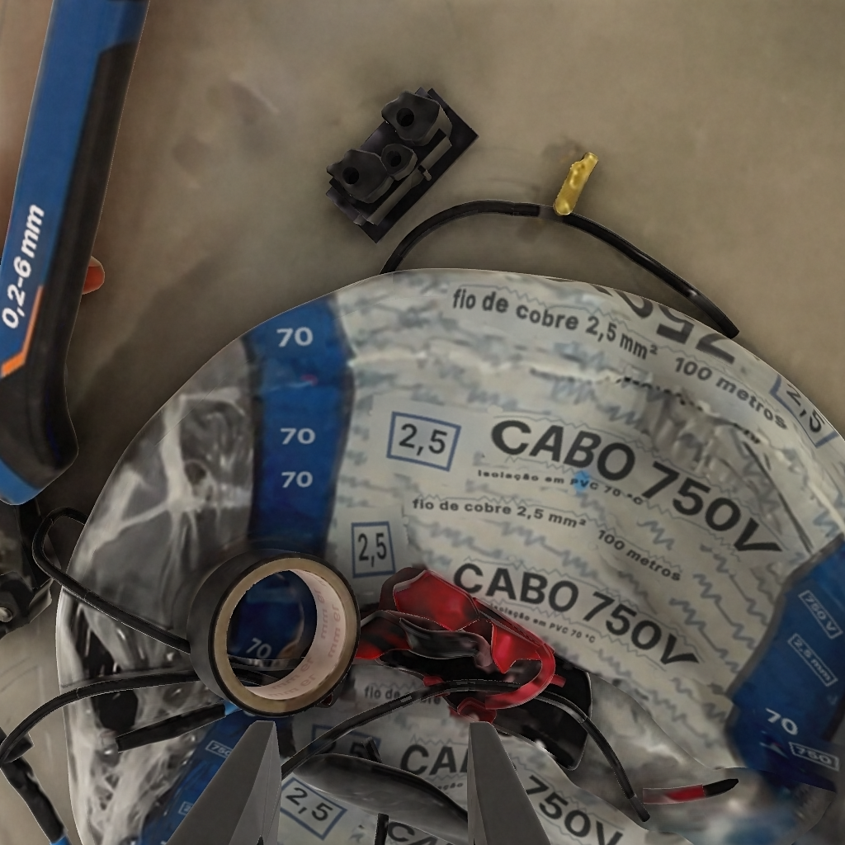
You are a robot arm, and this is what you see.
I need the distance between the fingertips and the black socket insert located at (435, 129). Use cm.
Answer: Right now, the black socket insert located at (435, 129) is 15.4cm from the gripper tips.
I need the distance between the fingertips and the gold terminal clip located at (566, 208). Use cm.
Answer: Right now, the gold terminal clip located at (566, 208) is 15.4cm from the gripper tips.
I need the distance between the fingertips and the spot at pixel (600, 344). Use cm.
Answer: Right now, the spot at pixel (600, 344) is 11.8cm from the gripper tips.
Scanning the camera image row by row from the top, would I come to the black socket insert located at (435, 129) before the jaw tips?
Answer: Yes.
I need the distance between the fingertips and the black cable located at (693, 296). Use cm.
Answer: Right now, the black cable located at (693, 296) is 16.0cm from the gripper tips.
